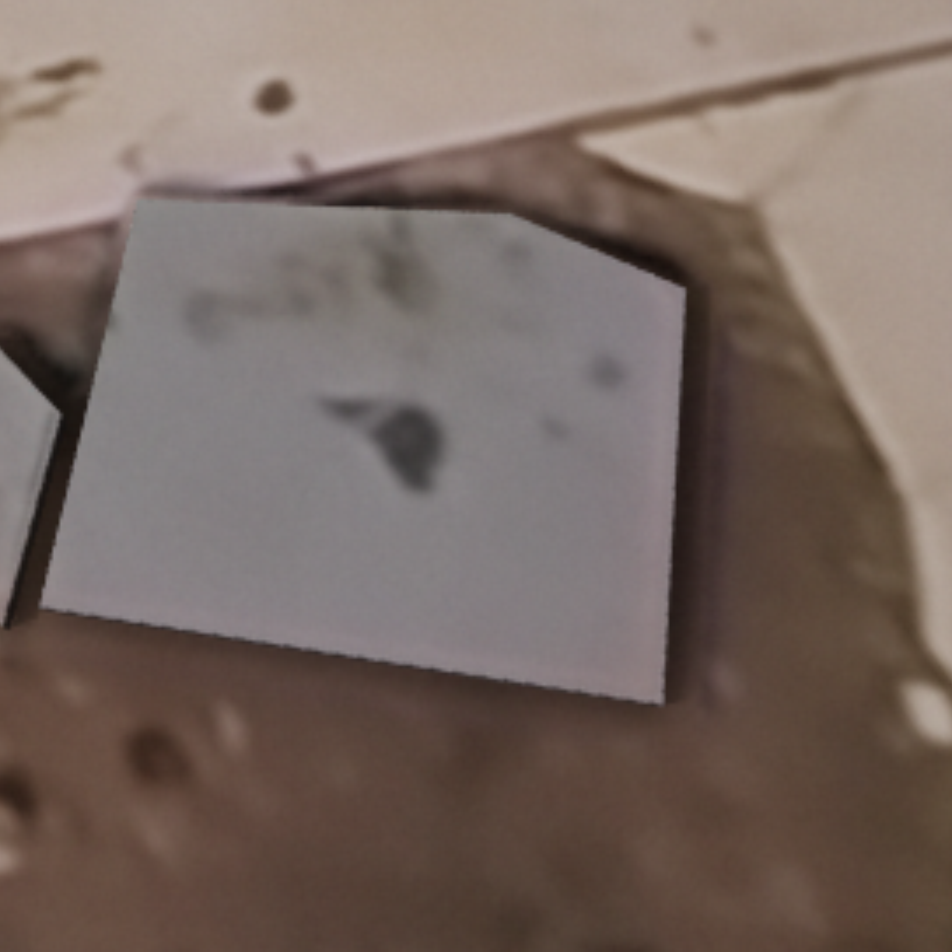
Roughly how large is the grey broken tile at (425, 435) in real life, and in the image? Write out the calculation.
Physical size ≈ 18.0 cm
Edge pixels: (94, 384), (675, 475)
Apparent size = √((675 - 94)² + (475 - 384)²) = 588 px
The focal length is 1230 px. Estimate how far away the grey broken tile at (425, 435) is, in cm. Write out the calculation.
Depth = focal length × physical size / apparent size = 1230 × 18.0 / 588 = 37.7 cm
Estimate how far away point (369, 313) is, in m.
0.387
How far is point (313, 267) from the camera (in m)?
0.391
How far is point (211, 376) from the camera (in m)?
0.378
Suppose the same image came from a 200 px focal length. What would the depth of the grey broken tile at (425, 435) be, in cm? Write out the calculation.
Depth = focal length × physical size / apparent size = 200 × 18.0 / 588 = 6.1 cm
